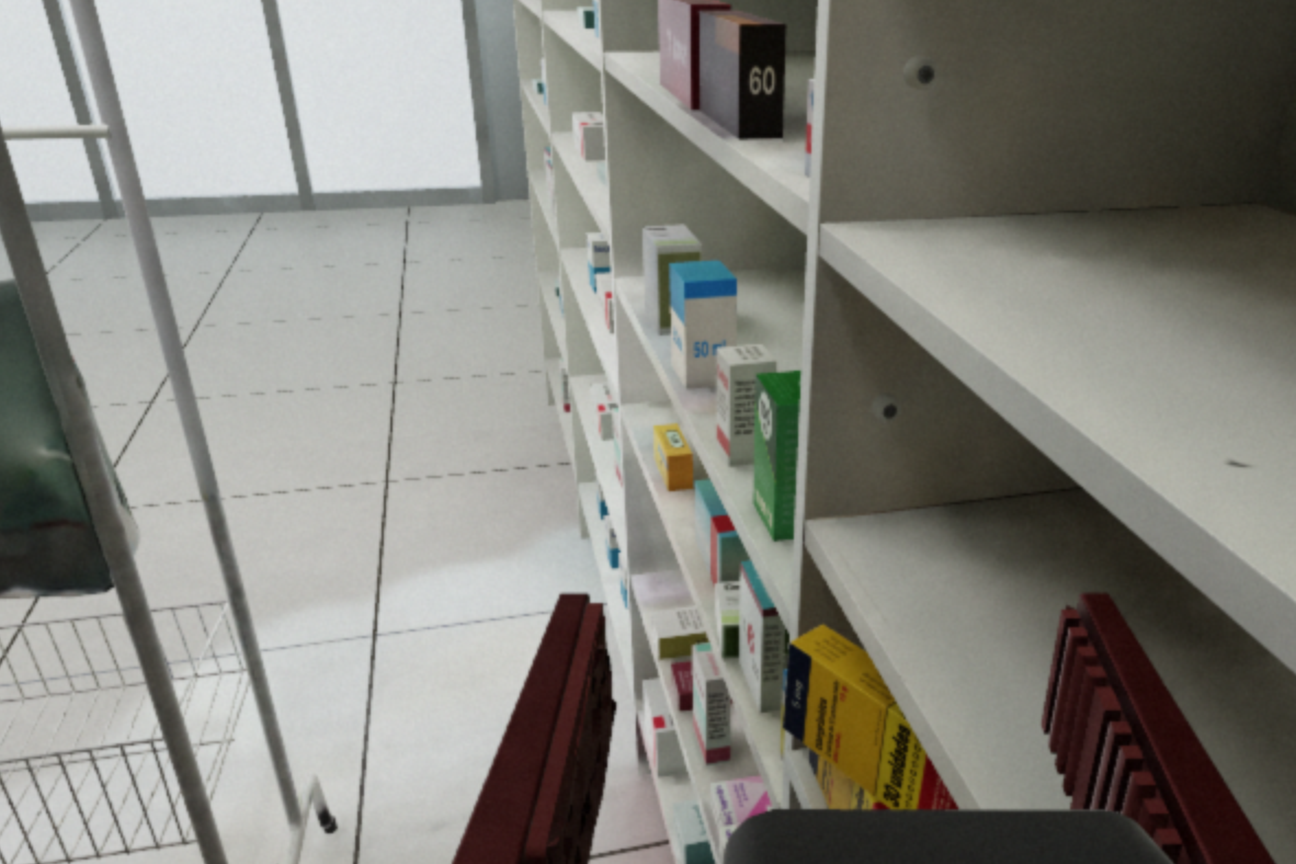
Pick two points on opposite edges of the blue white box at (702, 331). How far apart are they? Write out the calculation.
Physical size ≈ 9.9 cm
Opposite edges: (702, 261), (702, 388)
Size in pixels = 388 − 261 = 127 px
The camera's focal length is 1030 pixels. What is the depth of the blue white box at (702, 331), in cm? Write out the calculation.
Distance = focal length × physical size ÷ size in pixels = 1030 × 9.9 ÷ 127 = 80.3 cm
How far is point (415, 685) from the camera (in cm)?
156.6
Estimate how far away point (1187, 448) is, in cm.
24.4
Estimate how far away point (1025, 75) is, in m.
0.419
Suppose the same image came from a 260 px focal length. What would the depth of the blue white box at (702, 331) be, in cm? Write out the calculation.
Distance = focal length × physical size ÷ size in pixels = 260 × 9.9 ÷ 127 = 20.3 cm
